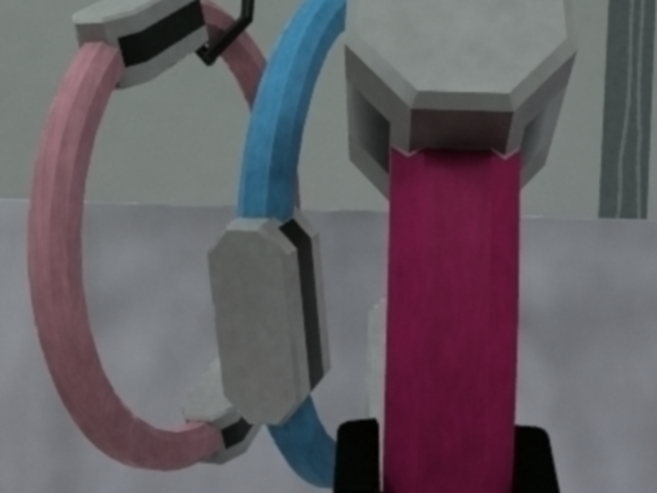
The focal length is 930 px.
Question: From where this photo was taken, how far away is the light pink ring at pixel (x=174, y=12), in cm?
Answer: Looking through the camera, the light pink ring at pixel (x=174, y=12) is about 50.8 centimetres away.

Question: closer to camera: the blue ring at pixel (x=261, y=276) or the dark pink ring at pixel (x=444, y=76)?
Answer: Between the blue ring at pixel (x=261, y=276) and the dark pink ring at pixel (x=444, y=76), the lens is nearest to the dark pink ring.

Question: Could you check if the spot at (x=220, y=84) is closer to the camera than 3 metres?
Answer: Yes

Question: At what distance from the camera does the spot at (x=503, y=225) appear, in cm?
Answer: Looking through the camera, the spot at (x=503, y=225) is about 15.1 centimetres away.

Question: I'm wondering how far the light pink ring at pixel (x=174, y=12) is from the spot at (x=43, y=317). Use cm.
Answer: The Euclidean distance from the spot at (x=43, y=317) to the light pink ring at pixel (x=174, y=12) measures 17.7 centimetres.

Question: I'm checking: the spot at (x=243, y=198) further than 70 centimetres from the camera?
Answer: No

